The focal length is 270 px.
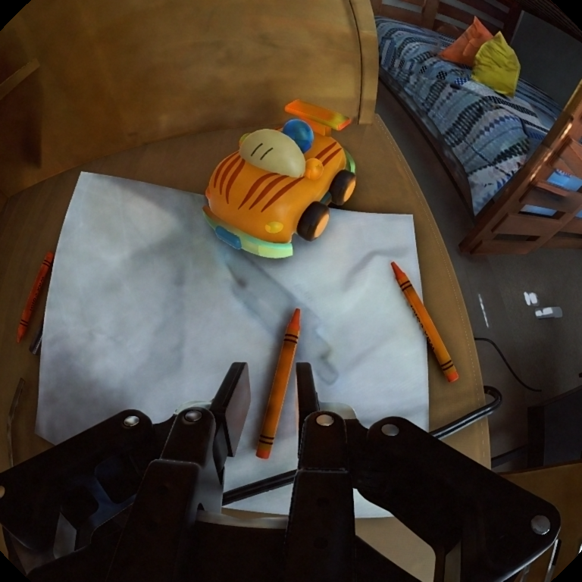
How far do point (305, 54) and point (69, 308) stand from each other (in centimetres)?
28.9

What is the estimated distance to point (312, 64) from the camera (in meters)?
0.19

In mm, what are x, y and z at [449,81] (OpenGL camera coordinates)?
(725, 962, -815)

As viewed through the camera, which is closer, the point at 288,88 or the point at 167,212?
the point at 167,212

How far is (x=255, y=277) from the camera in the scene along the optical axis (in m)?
0.17

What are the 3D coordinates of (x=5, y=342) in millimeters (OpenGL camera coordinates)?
(-280, -50, -153)

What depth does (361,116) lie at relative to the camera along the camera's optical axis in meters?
0.25

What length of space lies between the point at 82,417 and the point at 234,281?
0.15 meters

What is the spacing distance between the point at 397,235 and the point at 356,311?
0.222ft

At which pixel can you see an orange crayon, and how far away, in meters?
(411, 291), 0.166 meters

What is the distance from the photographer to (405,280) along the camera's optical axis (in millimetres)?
169

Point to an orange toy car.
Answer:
(280, 179)

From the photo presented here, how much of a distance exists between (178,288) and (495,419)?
117.5 centimetres

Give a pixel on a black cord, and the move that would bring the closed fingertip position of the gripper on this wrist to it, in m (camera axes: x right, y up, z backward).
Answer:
[230, 494], offset (-0.023, -0.066, 0.005)

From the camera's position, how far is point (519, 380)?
803 mm

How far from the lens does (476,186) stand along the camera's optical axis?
844 mm

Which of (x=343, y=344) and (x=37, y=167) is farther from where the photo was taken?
(x=37, y=167)

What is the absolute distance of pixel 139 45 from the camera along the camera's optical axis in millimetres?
139

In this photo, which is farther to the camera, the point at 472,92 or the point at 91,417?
the point at 472,92

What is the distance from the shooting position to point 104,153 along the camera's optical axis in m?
0.24
